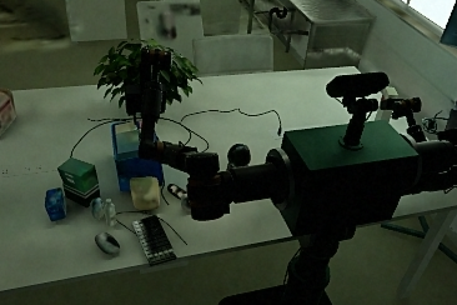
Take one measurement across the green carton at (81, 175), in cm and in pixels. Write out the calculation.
Real span ≈ 14.5 cm
Edges: (59, 166), (98, 183)
Span in pixels = √((98 - 59)² + (183 - 166)²) = 43 px
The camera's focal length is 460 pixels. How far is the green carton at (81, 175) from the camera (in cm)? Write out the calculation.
Depth = focal length × real span / span in pixels = 460 × 14.5 / 43 = 155.1 cm
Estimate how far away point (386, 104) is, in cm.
193.6
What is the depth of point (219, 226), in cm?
166.1
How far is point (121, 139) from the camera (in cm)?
170.8
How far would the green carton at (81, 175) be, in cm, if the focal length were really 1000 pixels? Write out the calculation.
Depth = focal length × real span / span in pixels = 1000 × 14.5 / 43 = 337.2 cm
